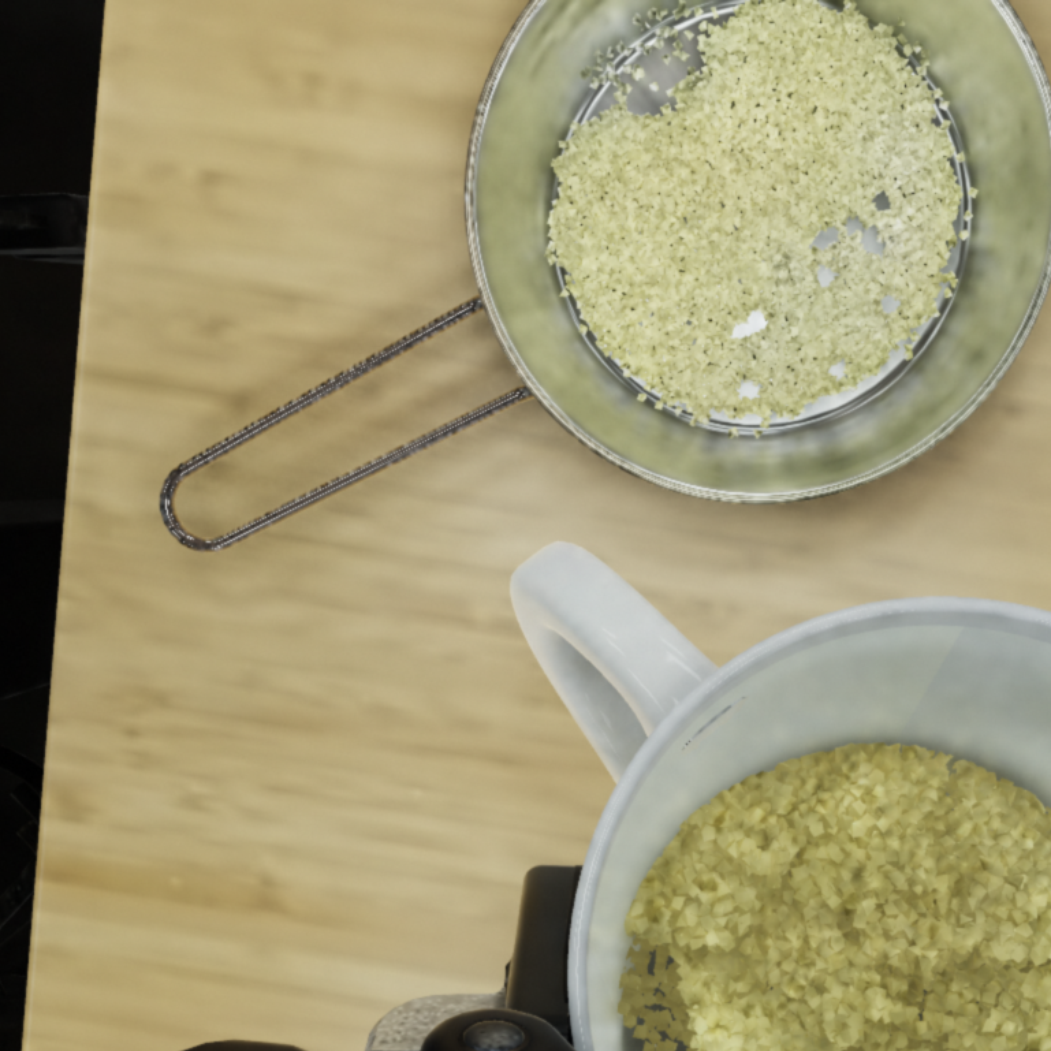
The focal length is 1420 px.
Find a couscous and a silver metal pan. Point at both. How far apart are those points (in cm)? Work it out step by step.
Couscous: pixel (916, 156), depth ≈ 30.1 cm
Silver metal pan: pixel (525, 293), depth ≈ 30.1 cm
Difference across the image ≈ 8.8 cm
Depth difference = 30.1 - 30.1 = 0.0 cm
Total distance = √(difference across the image² + depth difference²) = √(8.8² + 0.0²) = 8.8 cm
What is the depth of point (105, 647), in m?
0.334
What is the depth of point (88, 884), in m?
0.344
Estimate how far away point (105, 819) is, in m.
0.341
